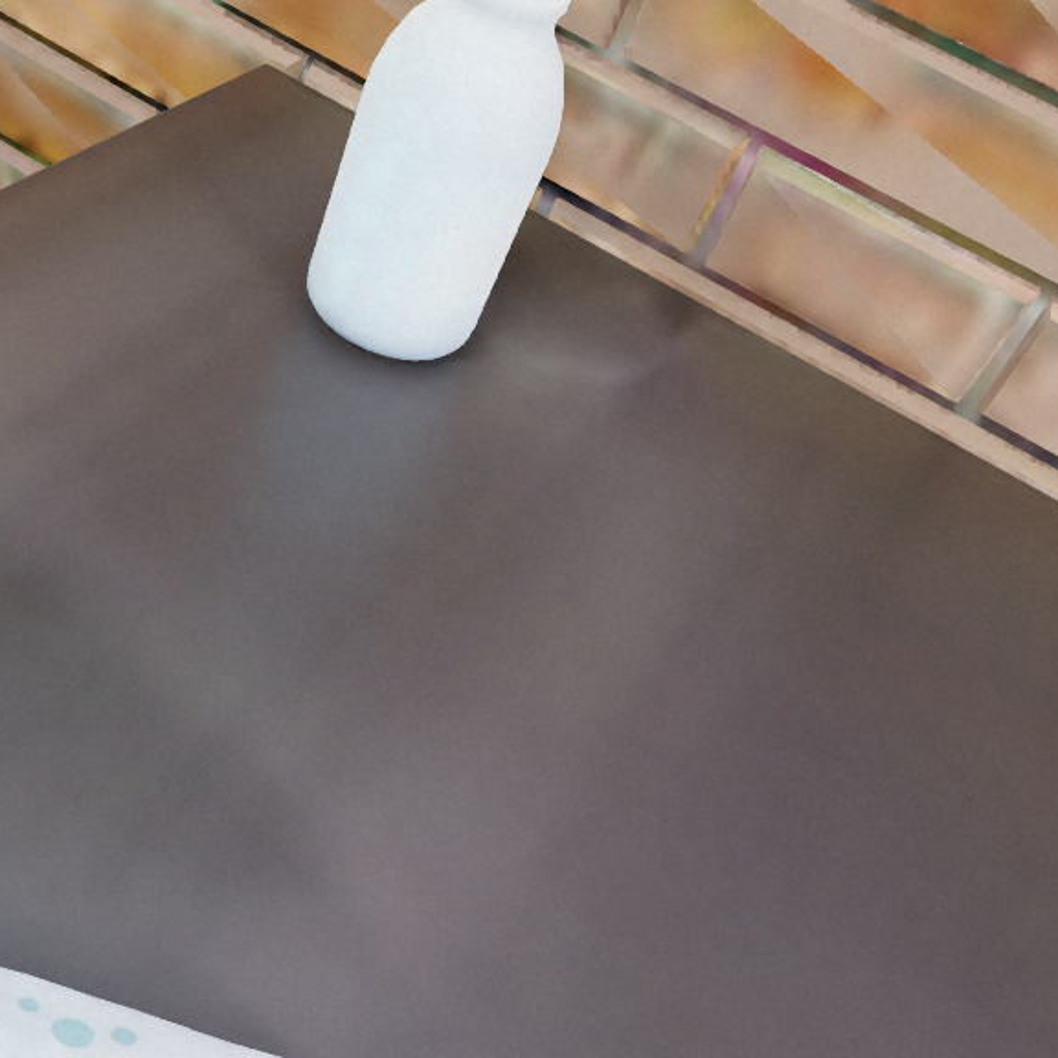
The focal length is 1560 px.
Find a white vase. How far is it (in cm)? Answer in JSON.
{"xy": [412, 259], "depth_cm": 50.4}
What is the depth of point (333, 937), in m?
0.36
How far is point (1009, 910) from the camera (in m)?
0.43
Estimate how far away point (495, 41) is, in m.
0.47
